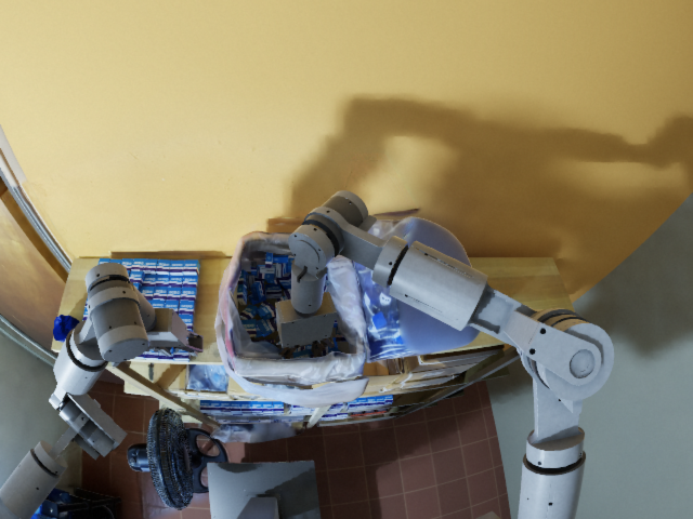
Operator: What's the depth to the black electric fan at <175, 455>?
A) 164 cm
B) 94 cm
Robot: B) 94 cm
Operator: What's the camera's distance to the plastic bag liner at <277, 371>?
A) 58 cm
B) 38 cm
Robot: A) 58 cm
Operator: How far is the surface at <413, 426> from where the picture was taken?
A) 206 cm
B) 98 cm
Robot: A) 206 cm
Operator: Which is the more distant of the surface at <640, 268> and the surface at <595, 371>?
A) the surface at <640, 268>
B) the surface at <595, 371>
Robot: A) the surface at <640, 268>
